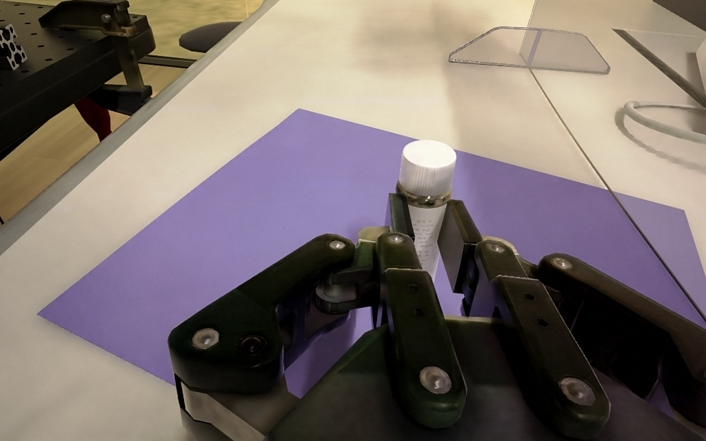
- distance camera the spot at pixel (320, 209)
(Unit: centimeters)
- 27.1 centimeters, roughly.
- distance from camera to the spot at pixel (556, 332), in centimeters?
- Roughly 8.5 centimeters.
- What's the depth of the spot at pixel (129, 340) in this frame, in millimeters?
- About 191 millimeters from the camera.
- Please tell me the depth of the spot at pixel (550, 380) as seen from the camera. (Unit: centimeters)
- It's about 7.3 centimeters away.
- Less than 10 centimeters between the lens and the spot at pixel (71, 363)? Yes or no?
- No.
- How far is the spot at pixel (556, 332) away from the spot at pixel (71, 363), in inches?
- 8.0 inches or so.
